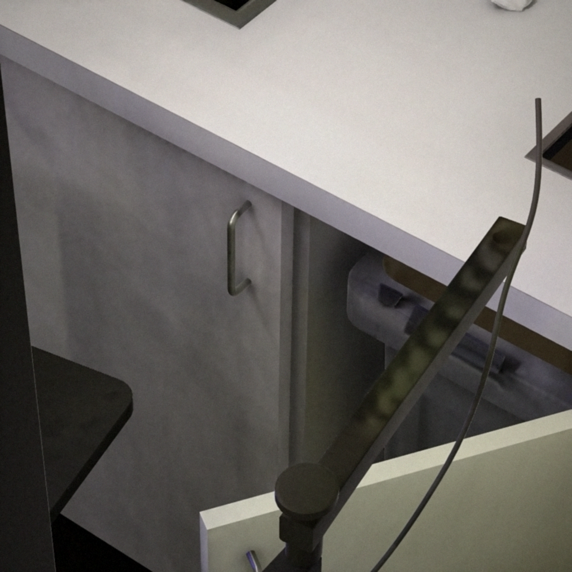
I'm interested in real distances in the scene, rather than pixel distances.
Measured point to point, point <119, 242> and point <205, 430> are 0.24 meters apart.
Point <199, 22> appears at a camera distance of 2.04 meters.
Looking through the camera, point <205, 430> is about 2.27 meters away.
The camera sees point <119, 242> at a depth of 2.17 meters.
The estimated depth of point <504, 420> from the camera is 2.06 meters.
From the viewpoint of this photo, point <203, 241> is 2.08 meters away.
